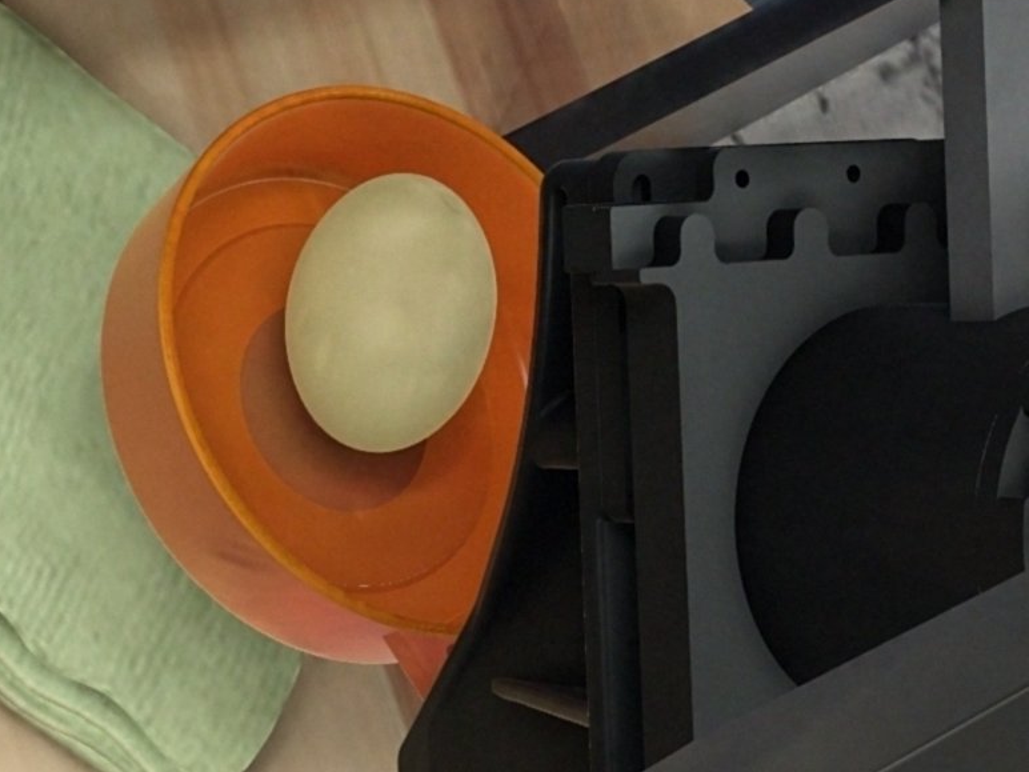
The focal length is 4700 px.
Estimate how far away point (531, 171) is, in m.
0.747
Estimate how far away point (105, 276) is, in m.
0.778
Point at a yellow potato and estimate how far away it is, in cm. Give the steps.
Location: (387, 304)
Endpoints: (391, 174), (391, 450)
Size in the image = 450 − 174 = 276 px
Actual size ≈ 4.4 cm
Distance from the camera = focal length × actual size ÷ size in the image = 4700 × 4.4 ÷ 276 = 74.9 cm
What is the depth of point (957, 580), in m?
0.586
